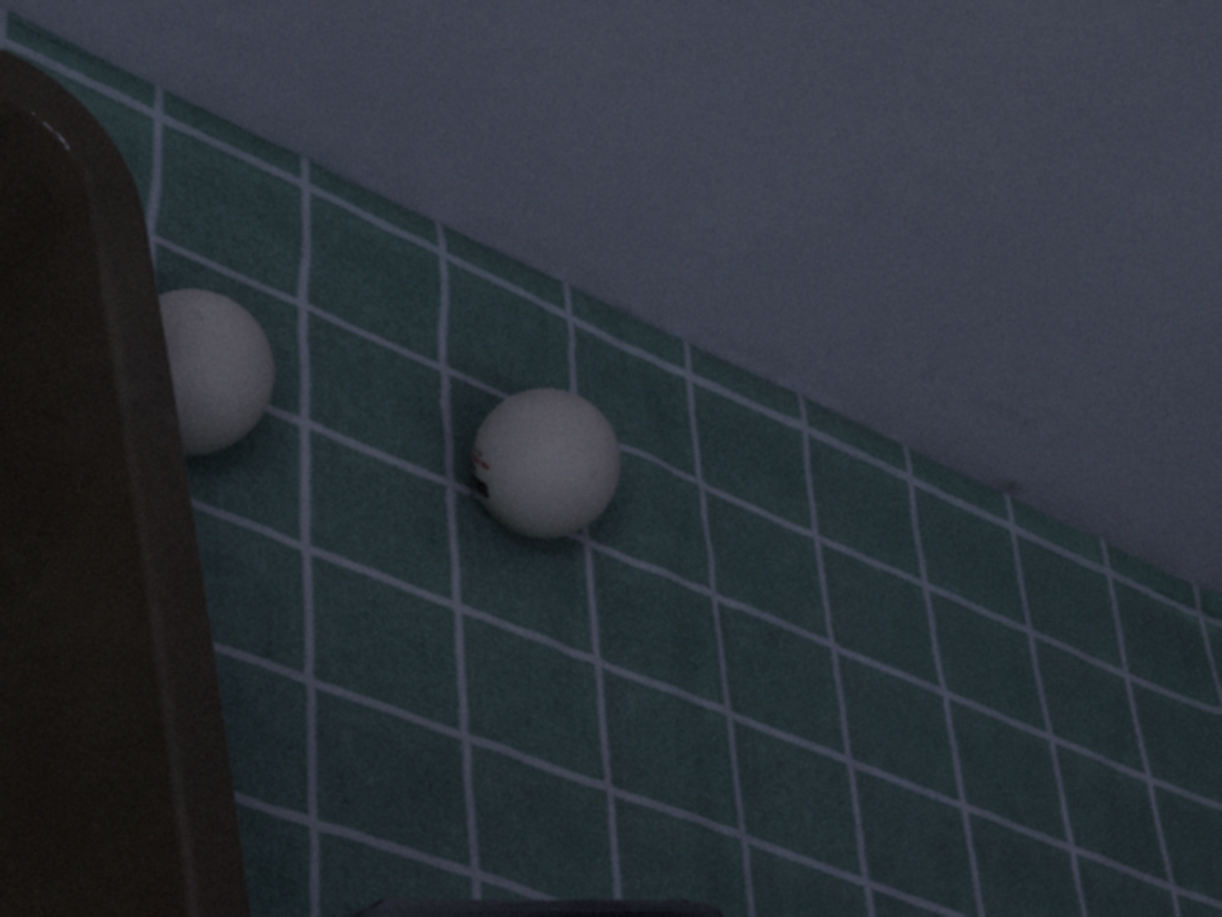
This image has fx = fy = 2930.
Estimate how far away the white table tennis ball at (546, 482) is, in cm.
78.1
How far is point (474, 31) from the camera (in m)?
0.79
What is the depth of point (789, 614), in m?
0.86
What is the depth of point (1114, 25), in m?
0.81
